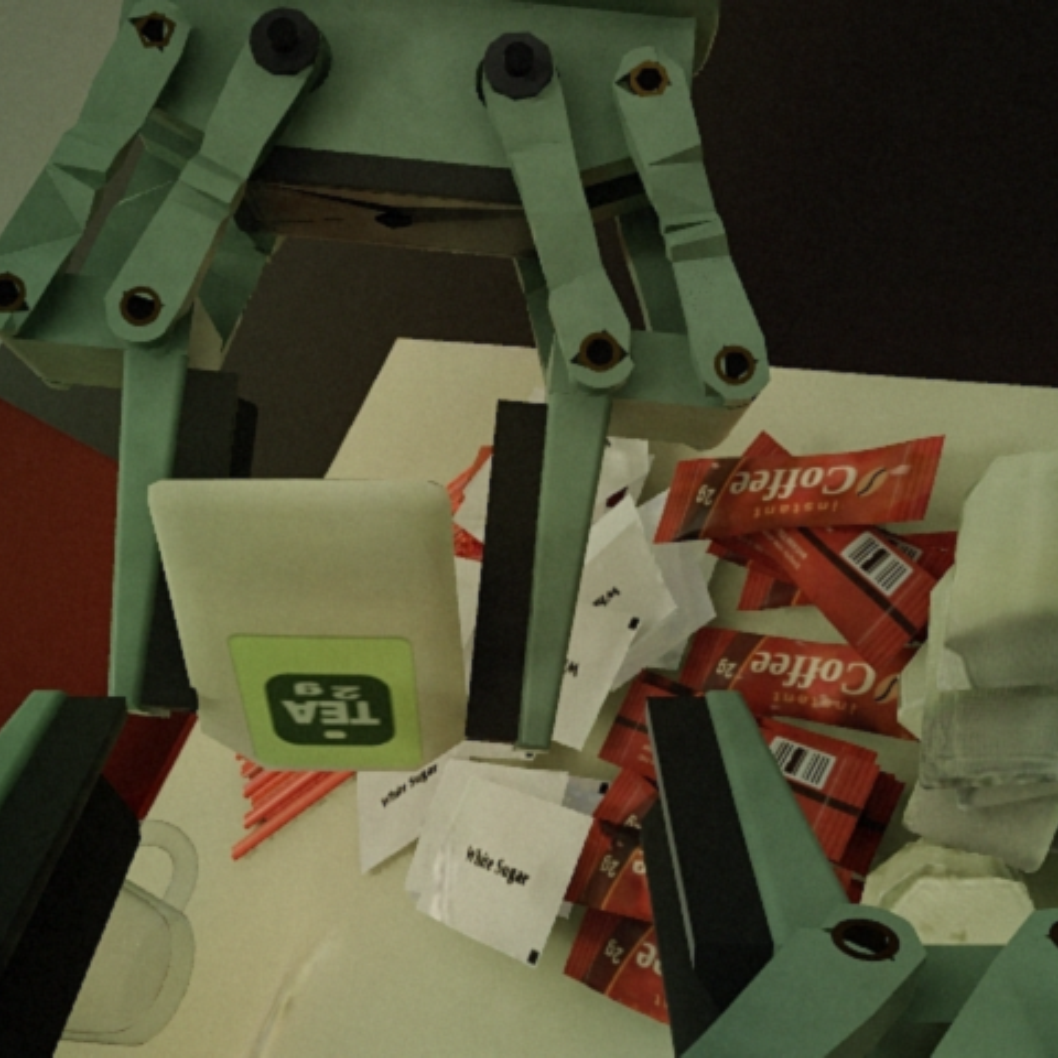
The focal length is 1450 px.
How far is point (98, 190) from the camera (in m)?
0.211
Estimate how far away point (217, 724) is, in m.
0.210
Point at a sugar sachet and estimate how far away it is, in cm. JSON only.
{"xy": [497, 862], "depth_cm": 41.7}
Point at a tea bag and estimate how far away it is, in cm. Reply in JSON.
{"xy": [322, 589], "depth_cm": 18.6}
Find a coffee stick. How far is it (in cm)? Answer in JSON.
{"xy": [823, 494], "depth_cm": 40.0}
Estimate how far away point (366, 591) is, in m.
0.186
